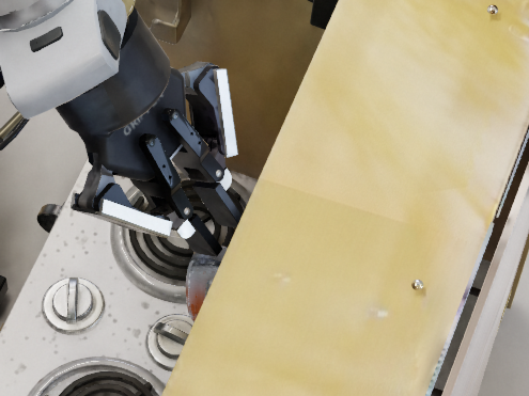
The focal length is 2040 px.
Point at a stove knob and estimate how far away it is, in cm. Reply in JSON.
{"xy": [74, 296], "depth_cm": 172.3}
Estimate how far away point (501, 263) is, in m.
1.351
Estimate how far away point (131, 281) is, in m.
1.754
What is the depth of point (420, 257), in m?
1.314
